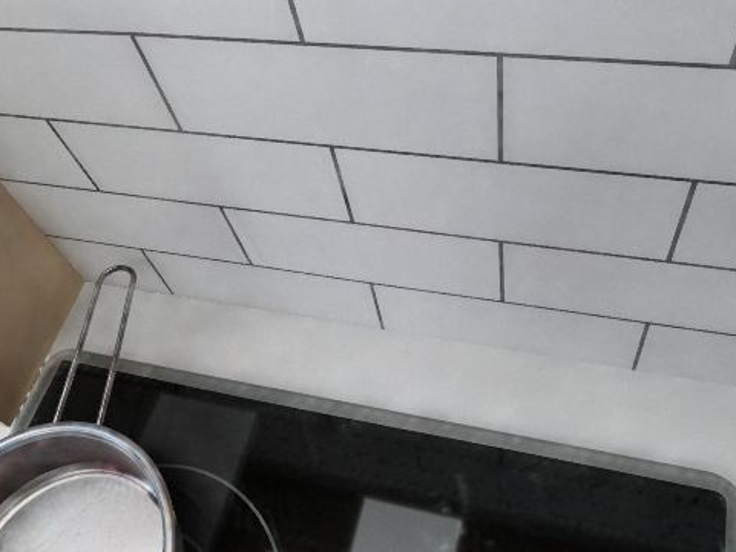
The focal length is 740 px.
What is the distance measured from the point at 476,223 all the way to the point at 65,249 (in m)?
0.191

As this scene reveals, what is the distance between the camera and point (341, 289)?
0.290 m

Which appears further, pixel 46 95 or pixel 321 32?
pixel 46 95

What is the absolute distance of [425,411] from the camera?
28.8 centimetres

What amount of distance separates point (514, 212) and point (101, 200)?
156 millimetres

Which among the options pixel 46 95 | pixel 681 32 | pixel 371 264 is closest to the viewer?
pixel 681 32

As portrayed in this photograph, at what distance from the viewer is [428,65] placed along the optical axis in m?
0.182

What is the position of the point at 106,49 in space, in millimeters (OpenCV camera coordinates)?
(-73, -63, 207)

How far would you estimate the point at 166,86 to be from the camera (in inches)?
8.43

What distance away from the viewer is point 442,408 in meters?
0.288

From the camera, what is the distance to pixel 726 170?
0.186 meters

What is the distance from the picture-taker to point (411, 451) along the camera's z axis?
0.276 meters

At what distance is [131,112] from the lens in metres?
0.229

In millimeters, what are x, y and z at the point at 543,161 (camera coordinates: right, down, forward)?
(47, -31, 200)

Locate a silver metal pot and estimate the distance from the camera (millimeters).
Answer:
[89, 499], 283 millimeters

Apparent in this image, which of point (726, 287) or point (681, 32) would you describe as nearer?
point (681, 32)

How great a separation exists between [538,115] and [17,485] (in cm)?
23.5

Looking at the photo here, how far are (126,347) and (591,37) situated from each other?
239 millimetres
